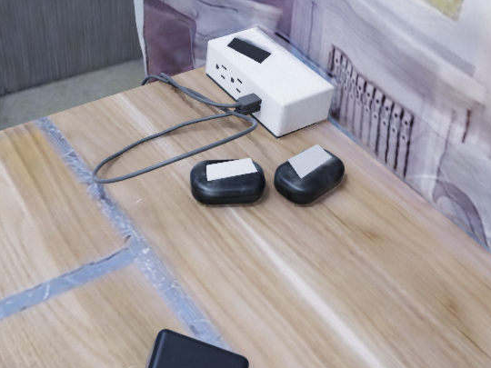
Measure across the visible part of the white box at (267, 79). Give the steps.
Actual span: about 14.9 cm
Edge pixels: (221, 37), (316, 123)
Span in the image = sqrt((316 - 221)^2 + (123 - 37)^2) = 128 px
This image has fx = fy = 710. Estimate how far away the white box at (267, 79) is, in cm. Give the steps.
Distance = focal length * actual span / span in the image = 710 * 14.9 / 128 = 82.6 cm
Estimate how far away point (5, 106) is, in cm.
214.6
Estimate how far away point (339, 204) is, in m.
0.68
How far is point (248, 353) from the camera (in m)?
0.55
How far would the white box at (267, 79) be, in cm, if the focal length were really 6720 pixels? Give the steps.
Distance = focal length * actual span / span in the image = 6720 * 14.9 / 128 = 782.2 cm
